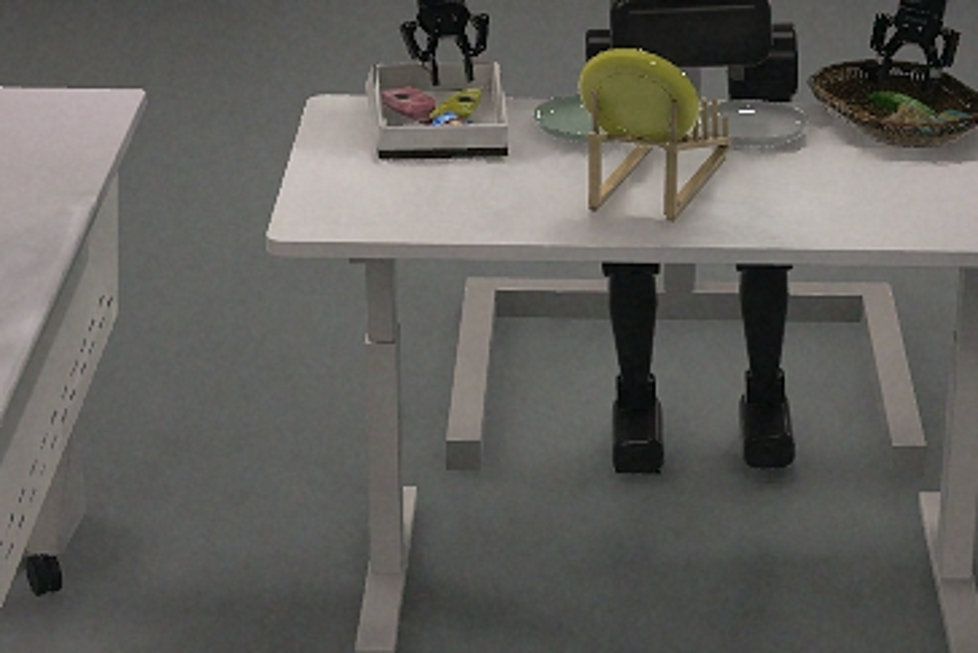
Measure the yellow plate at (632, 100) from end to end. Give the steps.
Real size ≈ 17.4 cm
Endpoints: (580, 85), (698, 102)
Size in pixels = √((698 − 580)² + (102 − 85)²) = 119 px
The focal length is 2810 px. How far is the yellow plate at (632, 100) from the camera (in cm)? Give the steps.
Depth = focal length × real size ÷ size in pixels = 2810 × 17.4 ÷ 119 = 410.9 cm
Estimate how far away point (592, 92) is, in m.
4.027
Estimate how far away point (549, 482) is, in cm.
488.5
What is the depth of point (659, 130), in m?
4.059
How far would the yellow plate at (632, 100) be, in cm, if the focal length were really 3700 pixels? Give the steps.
Depth = focal length × real size ÷ size in pixels = 3700 × 17.4 ÷ 119 = 541.0 cm
